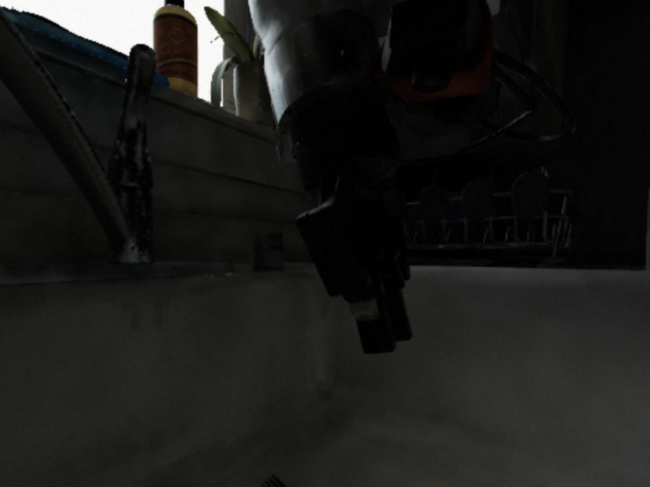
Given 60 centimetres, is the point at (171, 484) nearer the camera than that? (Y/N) Y
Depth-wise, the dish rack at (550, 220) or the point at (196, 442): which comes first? the point at (196, 442)
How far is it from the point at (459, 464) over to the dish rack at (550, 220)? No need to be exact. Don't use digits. fifty-nine centimetres
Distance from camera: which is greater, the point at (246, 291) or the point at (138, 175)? the point at (246, 291)
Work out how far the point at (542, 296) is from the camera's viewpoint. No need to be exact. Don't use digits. thirty-seven centimetres
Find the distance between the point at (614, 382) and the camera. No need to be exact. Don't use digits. thirty-three centimetres
